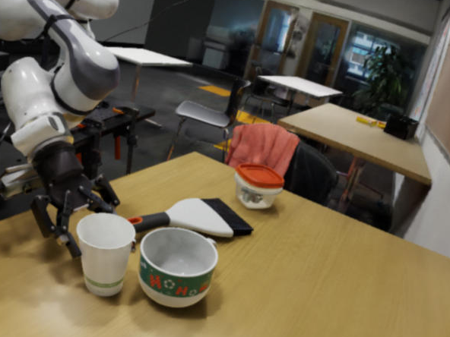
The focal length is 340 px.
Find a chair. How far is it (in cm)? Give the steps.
Pixel: (232, 113)
Opposite edges: (174, 111), (226, 127)
Size in the image = sqrt((226 - 174)^2 + (127 - 111)^2) = 54 px
Real size: about 41.3 cm
Depth = focal length * real size / size in the image = 340 * 41.3 / 54 = 260.0 cm
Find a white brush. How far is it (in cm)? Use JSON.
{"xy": [202, 216], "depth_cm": 70.1}
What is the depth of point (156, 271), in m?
0.44
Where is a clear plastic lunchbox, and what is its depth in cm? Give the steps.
Pixel: (247, 199)
Opposite edges: (235, 187), (273, 200)
Size in the image = sqrt((273 - 235)^2 + (200 - 187)^2) = 40 px
Real size: about 10.4 cm
Depth = focal length * real size / size in the image = 340 * 10.4 / 40 = 88.4 cm
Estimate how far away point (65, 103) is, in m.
0.53
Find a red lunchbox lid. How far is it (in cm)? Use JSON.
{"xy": [261, 174], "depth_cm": 87.5}
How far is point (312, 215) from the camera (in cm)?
90.1
